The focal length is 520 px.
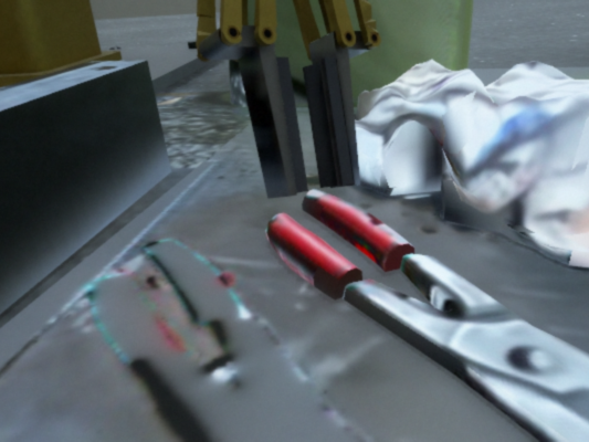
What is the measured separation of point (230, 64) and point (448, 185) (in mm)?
314

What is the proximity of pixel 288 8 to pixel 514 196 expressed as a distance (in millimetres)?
290

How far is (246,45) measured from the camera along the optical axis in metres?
0.242

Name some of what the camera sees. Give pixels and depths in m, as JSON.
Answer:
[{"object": "red handled tin snips", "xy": [586, 395], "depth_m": 0.140}]

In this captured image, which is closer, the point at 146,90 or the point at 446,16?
the point at 146,90

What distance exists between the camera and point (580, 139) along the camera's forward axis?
0.222 metres

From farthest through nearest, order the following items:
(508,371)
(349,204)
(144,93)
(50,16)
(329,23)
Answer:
(50,16)
(144,93)
(329,23)
(349,204)
(508,371)

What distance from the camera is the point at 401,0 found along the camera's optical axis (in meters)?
0.421

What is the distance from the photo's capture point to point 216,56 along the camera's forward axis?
0.252 metres

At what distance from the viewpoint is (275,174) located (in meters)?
0.260

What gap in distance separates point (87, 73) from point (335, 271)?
193 mm

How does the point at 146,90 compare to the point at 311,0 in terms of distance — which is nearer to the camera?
the point at 146,90

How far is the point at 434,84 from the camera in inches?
12.65

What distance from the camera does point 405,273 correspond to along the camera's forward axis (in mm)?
215

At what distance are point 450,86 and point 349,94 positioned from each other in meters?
0.058

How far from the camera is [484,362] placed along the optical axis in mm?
156

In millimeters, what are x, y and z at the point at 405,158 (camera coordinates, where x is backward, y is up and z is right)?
(-285, 35, 61)

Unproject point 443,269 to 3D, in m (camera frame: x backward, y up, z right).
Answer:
(-0.204, -0.019, 0.059)
